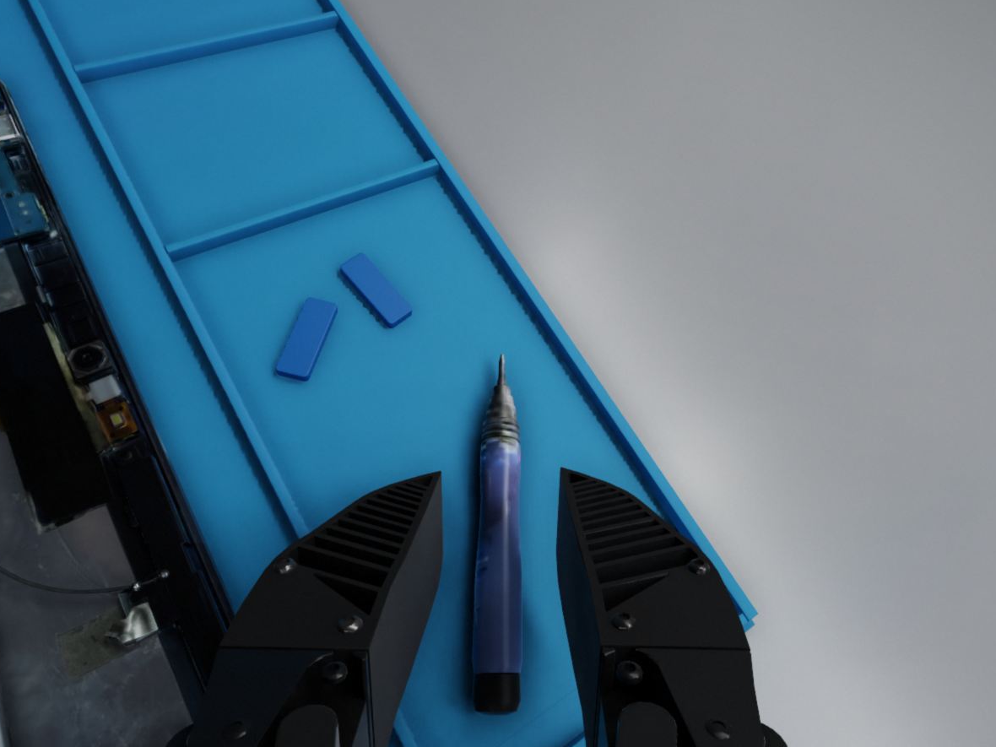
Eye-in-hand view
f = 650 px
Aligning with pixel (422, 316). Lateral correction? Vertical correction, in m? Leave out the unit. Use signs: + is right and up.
[-0.026, +0.038]
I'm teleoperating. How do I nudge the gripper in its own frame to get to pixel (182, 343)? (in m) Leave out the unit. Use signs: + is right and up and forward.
[-0.089, +0.035, +0.035]
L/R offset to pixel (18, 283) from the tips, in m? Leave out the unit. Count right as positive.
-0.128
